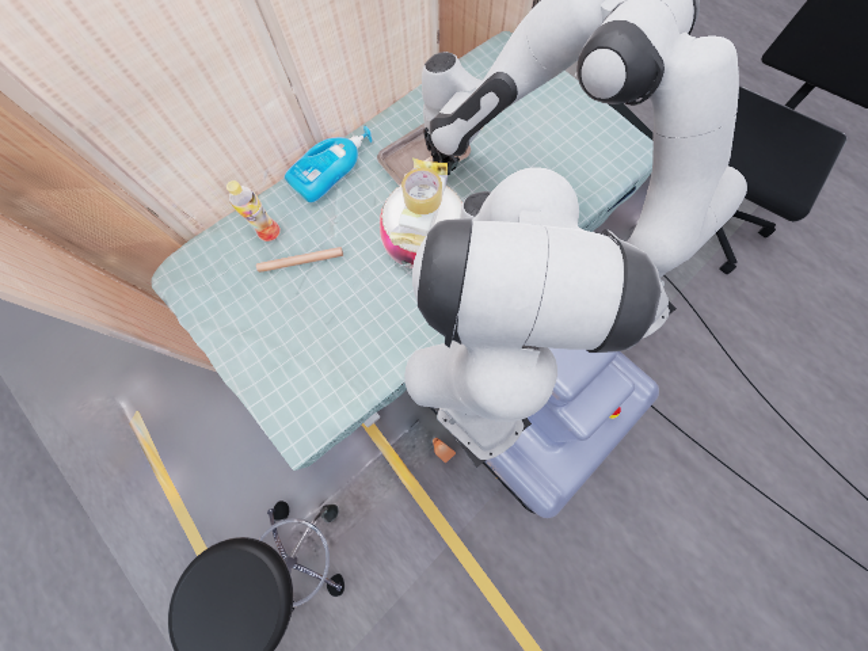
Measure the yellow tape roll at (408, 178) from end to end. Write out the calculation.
True span ≈ 10.7 cm
Edge pixels: (421, 168), (421, 213)
Span in pixels = 213 - 168 = 45 px
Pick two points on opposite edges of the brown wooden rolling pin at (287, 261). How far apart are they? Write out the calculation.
True span ≈ 24.5 cm
Edge pixels: (256, 268), (342, 251)
Span in pixels = √((342 - 256)² + (268 - 251)²) = 88 px
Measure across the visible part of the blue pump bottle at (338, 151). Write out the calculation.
True span ≈ 29.6 cm
Edge pixels: (295, 191), (366, 127)
Span in pixels = √((366 - 295)² + (191 - 127)²) = 96 px
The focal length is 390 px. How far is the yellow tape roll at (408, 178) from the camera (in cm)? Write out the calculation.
Distance = focal length × true span / span in pixels = 390 × 10.7 / 45 = 92.7 cm
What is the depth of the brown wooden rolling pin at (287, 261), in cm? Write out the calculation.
Distance = focal length × true span / span in pixels = 390 × 24.5 / 88 = 108.6 cm
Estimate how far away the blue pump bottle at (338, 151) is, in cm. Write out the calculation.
Distance = focal length × true span / span in pixels = 390 × 29.6 / 96 = 120.2 cm
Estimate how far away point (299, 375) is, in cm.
102.6
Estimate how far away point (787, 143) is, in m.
1.529
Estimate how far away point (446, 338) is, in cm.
36.5
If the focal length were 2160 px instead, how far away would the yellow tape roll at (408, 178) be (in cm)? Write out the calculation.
Distance = focal length × true span / span in pixels = 2160 × 10.7 / 45 = 513.6 cm
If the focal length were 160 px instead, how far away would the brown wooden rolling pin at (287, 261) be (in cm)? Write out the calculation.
Distance = focal length × true span / span in pixels = 160 × 24.5 / 88 = 44.5 cm
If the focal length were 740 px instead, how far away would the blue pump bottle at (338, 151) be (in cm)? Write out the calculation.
Distance = focal length × true span / span in pixels = 740 × 29.6 / 96 = 228.2 cm
